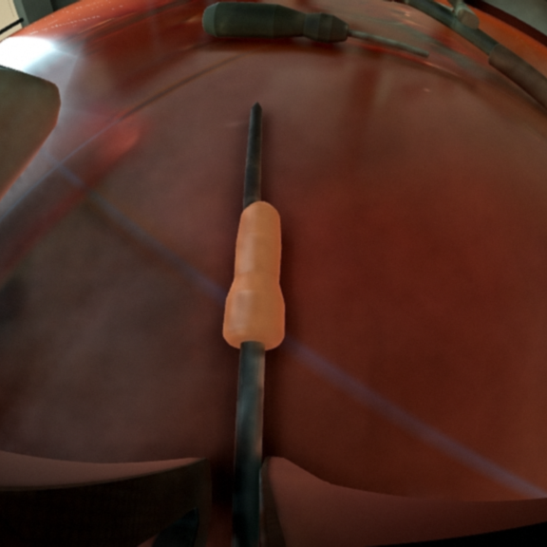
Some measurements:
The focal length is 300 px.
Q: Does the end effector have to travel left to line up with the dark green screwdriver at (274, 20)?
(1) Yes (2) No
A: 2
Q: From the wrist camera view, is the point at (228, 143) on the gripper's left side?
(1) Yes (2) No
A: 1
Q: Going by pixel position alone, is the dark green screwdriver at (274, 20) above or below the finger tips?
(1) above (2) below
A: 1
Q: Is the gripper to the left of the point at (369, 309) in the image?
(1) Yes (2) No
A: 1
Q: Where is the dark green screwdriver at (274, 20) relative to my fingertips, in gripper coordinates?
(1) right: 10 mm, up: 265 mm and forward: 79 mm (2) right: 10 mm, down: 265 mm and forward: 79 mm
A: 1
